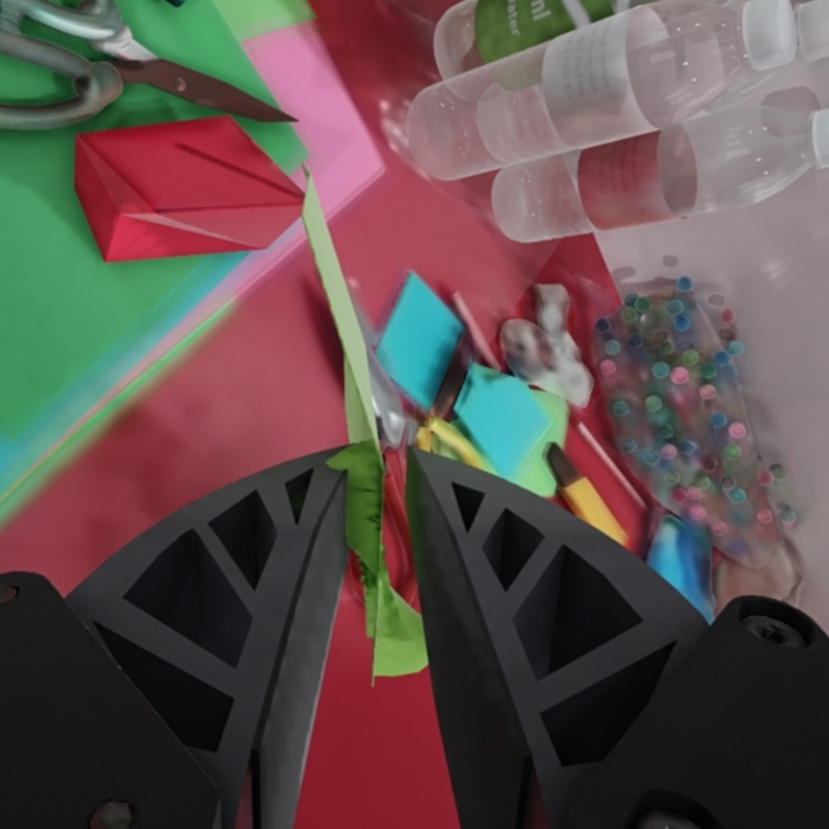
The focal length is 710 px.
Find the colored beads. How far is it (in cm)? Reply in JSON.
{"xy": [700, 444], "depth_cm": 65.2}
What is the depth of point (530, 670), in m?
0.062
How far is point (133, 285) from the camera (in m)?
0.322
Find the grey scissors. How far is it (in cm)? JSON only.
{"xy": [96, 86], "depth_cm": 30.1}
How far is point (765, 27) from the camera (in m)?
0.323
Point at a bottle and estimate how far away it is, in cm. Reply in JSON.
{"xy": [589, 79], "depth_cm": 36.6}
